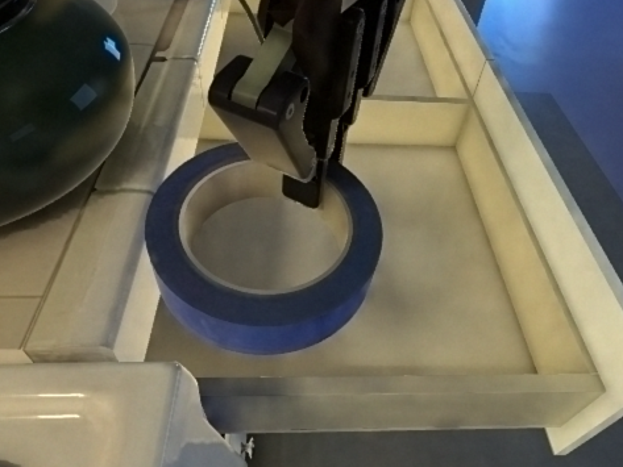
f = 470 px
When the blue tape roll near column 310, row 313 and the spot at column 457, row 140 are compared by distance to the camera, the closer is the blue tape roll near column 310, row 313.
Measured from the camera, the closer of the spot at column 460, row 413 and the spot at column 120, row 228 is the spot at column 120, row 228.
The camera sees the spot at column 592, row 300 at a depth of 13.7 inches.
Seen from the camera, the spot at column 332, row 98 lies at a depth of 7.2 inches.
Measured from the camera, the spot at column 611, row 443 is 43.9 inches away.
